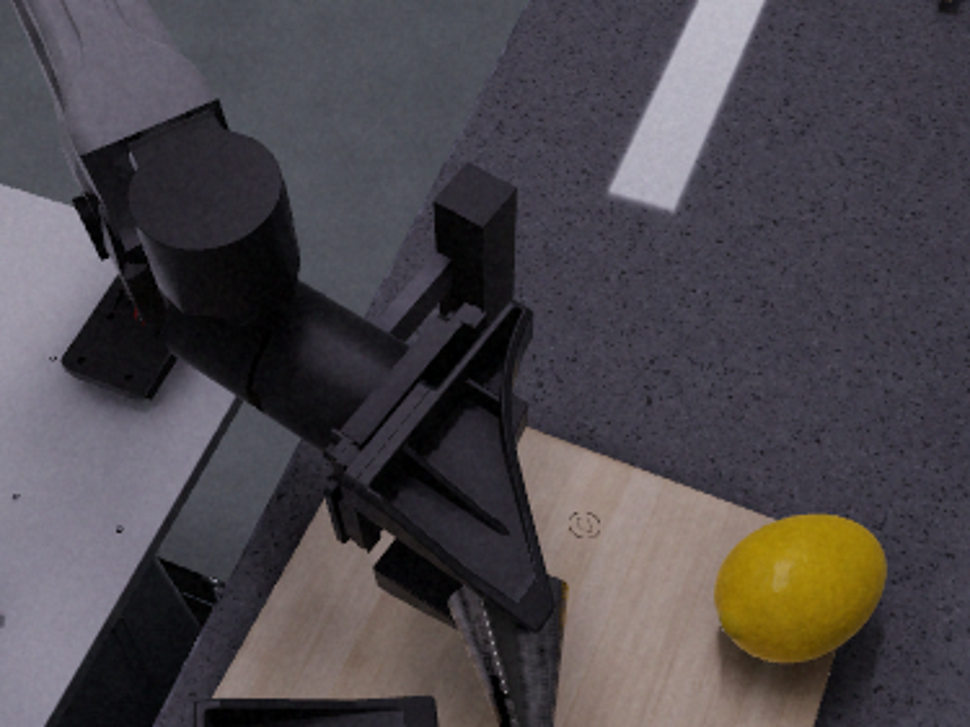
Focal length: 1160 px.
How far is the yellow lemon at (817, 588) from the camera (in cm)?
54.6
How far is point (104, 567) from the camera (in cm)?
76.4
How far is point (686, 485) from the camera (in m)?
0.66
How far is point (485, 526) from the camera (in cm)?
42.0
